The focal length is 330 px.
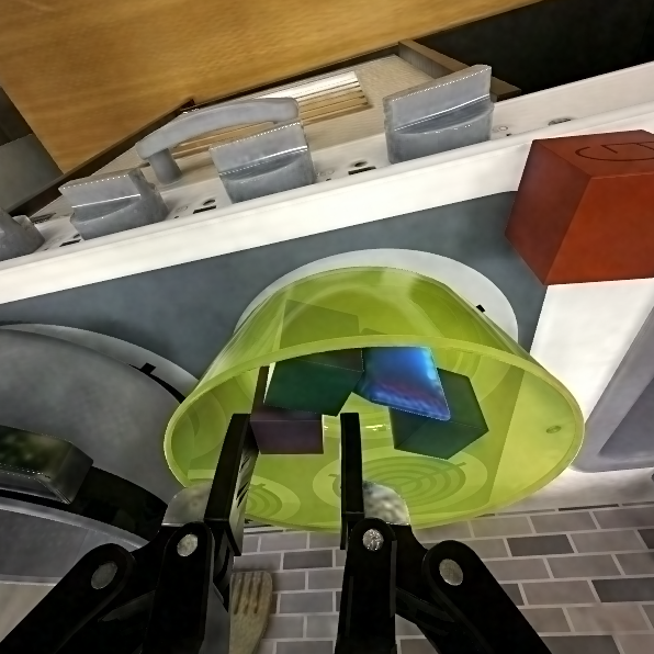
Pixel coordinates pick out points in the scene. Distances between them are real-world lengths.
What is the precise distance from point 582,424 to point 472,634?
5.3 cm

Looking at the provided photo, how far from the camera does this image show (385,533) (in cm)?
8.1

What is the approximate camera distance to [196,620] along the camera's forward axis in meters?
0.067

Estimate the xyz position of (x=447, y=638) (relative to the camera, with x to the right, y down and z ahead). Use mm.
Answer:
(30, 78, 81)

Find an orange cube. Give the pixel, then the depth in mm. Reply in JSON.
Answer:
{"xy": [594, 183], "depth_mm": 64}

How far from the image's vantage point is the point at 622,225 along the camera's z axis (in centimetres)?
6.9

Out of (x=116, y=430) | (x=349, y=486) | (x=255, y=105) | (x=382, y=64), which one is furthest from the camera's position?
(x=382, y=64)

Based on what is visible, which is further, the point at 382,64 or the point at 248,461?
the point at 382,64

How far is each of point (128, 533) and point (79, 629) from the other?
0.138ft

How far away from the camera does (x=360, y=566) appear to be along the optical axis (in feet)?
0.247

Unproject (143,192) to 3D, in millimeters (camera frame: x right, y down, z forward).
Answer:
(-78, -57, 143)

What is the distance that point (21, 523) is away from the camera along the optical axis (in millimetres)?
168

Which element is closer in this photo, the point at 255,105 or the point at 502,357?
the point at 502,357

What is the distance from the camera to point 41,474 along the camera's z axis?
0.261ft

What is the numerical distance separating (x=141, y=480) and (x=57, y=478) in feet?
0.119

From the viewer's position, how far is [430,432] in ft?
0.391

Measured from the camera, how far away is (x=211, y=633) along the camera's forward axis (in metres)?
0.070

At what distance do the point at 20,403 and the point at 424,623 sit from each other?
0.129 meters
